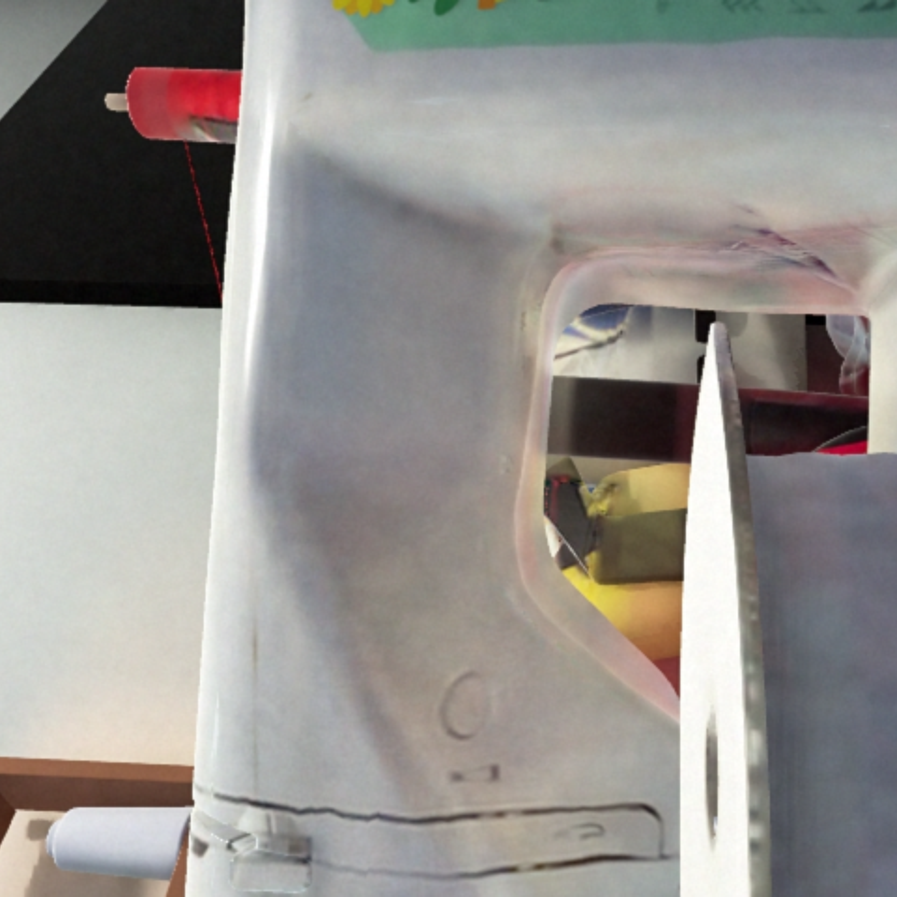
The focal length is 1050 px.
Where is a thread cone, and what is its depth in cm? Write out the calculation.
Pixel: (139, 843)
Edge pixels: (119, 807), (119, 876)
Size in pixels = 876 − 807 = 69 px
Physical size ≈ 5.2 cm
Depth = focal length × physical size ÷ size in pixels = 1050 × 5.2 ÷ 69 = 79.1 cm
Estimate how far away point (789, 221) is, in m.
0.282
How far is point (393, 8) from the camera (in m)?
0.264
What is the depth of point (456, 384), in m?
0.293
